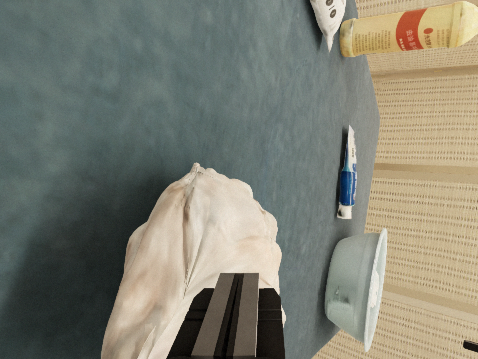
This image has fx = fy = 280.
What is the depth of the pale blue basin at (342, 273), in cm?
56.6
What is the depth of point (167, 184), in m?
0.192
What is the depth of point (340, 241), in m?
0.638
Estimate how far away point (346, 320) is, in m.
0.558
